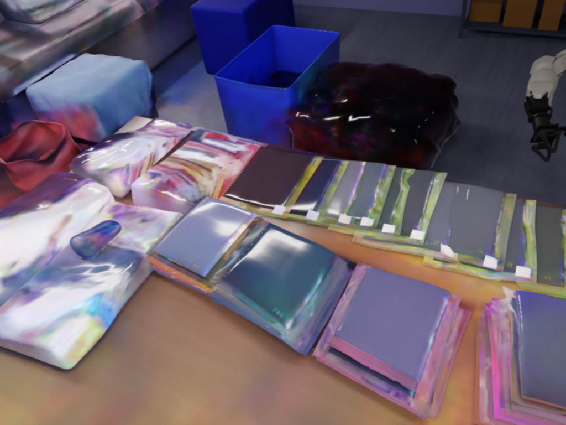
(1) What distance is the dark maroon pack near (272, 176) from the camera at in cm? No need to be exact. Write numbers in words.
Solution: one hundred eighty-five centimetres
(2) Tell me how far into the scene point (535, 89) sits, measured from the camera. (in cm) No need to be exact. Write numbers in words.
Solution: one hundred seventy-eight centimetres
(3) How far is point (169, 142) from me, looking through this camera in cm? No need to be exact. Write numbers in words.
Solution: two hundred six centimetres
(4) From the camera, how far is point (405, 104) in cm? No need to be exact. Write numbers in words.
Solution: two hundred eighty-three centimetres
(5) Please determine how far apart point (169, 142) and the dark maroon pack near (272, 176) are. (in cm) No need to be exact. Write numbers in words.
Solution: fifty-two centimetres
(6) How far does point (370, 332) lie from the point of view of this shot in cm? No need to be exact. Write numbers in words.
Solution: one hundred twenty-four centimetres
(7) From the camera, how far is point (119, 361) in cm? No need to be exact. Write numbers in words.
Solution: one hundred thirty-eight centimetres
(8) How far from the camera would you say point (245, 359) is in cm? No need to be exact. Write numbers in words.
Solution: one hundred thirty-three centimetres
